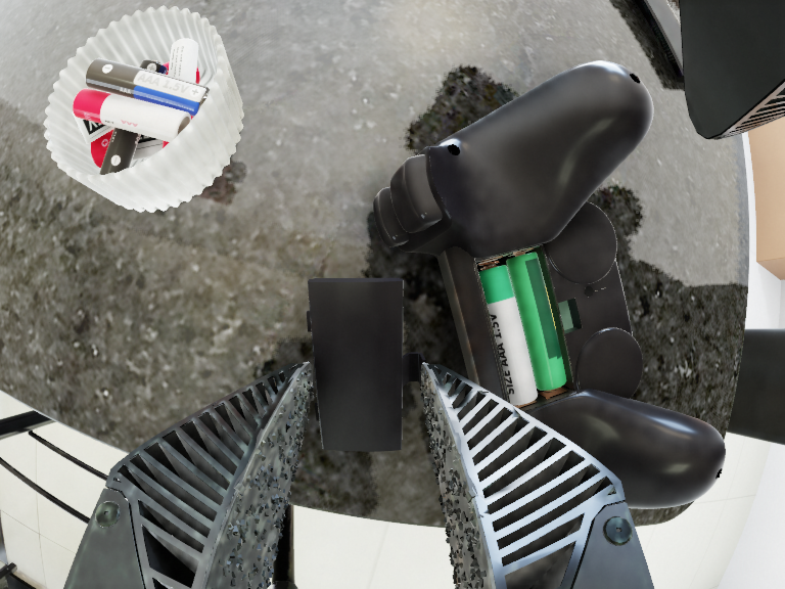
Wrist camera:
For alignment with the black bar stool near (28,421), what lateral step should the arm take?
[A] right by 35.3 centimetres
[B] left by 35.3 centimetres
B
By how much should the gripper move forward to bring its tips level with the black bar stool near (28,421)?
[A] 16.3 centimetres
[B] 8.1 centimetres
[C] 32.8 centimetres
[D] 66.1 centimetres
B
